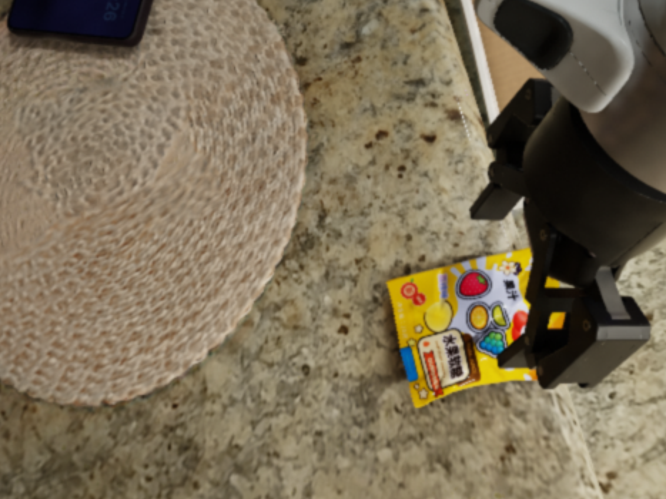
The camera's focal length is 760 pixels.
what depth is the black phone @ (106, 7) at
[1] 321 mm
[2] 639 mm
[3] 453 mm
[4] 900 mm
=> 2
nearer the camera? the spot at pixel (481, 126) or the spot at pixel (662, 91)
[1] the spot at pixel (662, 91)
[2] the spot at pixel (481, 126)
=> 1
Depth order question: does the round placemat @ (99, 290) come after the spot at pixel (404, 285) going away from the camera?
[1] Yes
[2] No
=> 1
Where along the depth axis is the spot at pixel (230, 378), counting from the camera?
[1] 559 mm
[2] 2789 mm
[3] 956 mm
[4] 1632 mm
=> 1
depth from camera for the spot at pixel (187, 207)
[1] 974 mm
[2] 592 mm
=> 2
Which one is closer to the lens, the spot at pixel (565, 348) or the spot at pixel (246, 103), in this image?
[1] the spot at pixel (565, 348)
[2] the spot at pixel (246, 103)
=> 1
